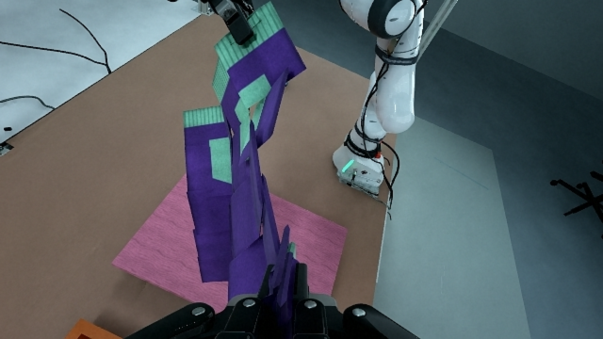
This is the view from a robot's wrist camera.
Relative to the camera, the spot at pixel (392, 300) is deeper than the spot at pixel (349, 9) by 40.0 inches.
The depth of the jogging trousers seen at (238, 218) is 12.7 inches.
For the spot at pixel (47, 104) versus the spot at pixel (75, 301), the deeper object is the spot at pixel (47, 104).
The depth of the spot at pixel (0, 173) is 30.6 inches.
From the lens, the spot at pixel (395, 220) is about 78.8 inches away.
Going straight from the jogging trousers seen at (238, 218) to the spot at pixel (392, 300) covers 64.0 inches.
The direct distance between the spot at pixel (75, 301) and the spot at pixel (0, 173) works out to 17.5 inches.
